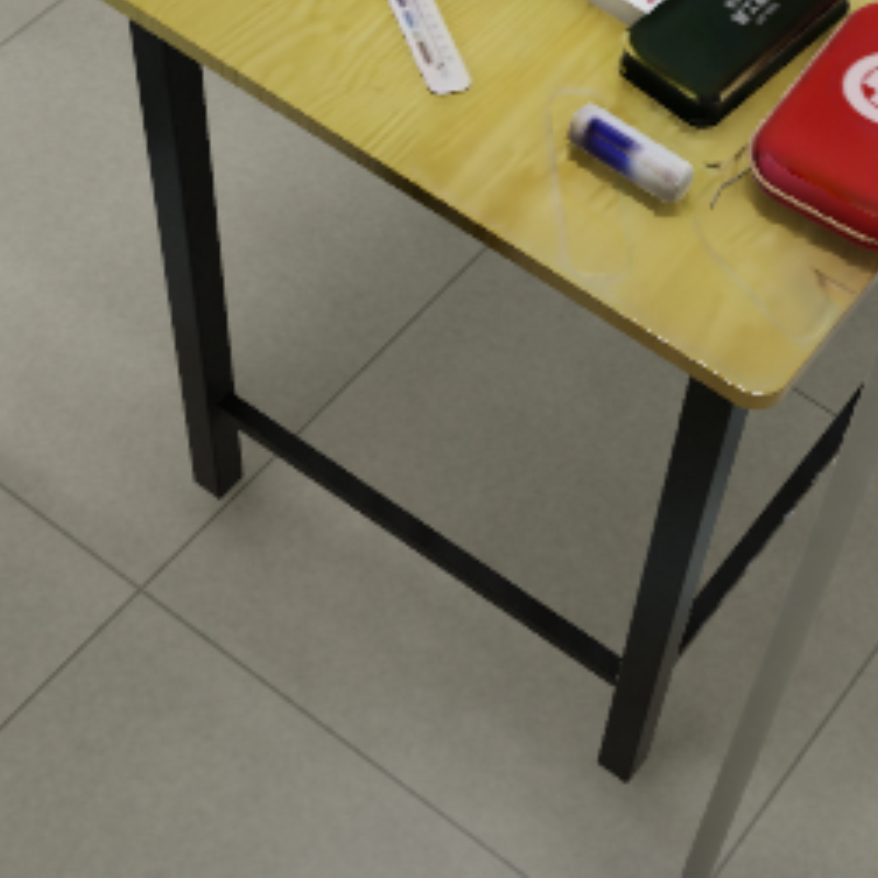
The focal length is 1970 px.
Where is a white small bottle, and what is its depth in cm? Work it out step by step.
Location: (659, 173)
Endpoints: (573, 117), (688, 190)
Span in the image = √((688 − 573)² + (190 − 117)²) = 136 px
Physical span ≈ 8.9 cm
Depth = focal length × physical span / span in the image = 1970 × 8.9 / 136 = 128.9 cm
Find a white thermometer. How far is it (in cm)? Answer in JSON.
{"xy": [428, 43], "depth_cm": 133.9}
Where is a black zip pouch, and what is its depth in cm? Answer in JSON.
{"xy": [764, 8], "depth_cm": 136.3}
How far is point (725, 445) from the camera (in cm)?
136.0
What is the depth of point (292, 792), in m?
1.795
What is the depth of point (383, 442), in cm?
201.8
